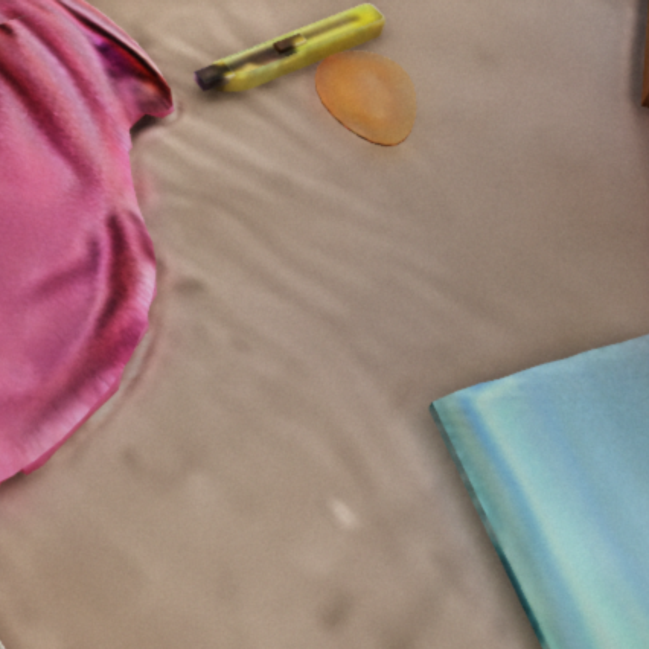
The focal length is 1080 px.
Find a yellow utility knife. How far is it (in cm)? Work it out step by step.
Position in the image: (355, 20)
Opposite edges: (284, 35), (297, 69)
Span in pixels = √((297 − 284)² + (69 − 35)²) = 36 px
Real span ≈ 1.7 cm
Depth = focal length × real span / span in pixels = 1080 × 1.7 / 36 = 51.0 cm
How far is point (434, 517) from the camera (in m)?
0.375
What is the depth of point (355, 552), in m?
0.364
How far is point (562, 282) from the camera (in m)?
0.438
